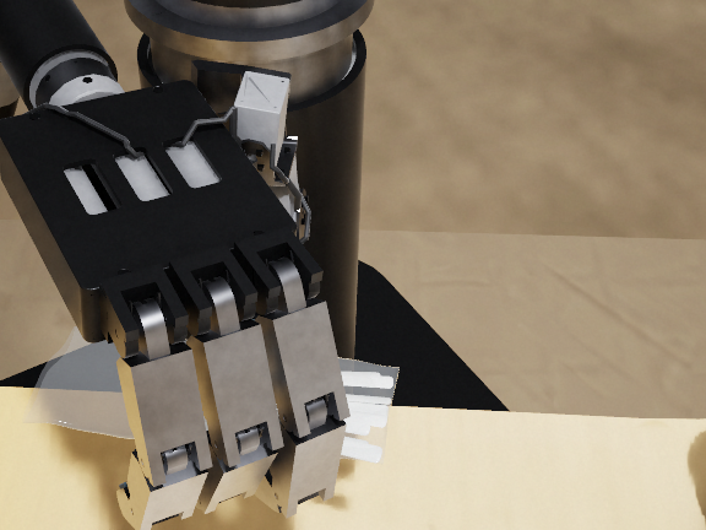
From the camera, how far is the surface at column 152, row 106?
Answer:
It's about 21.9 inches away.
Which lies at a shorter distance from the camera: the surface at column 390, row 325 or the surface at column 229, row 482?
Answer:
That's the surface at column 229, row 482.
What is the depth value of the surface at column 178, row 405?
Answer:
Close to 18.4 inches.
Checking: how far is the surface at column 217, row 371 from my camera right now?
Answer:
The camera is 18.6 inches from the surface at column 217, row 371.
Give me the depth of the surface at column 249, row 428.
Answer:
Close to 19.3 inches.
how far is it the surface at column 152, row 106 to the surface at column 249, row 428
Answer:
approx 6.7 inches
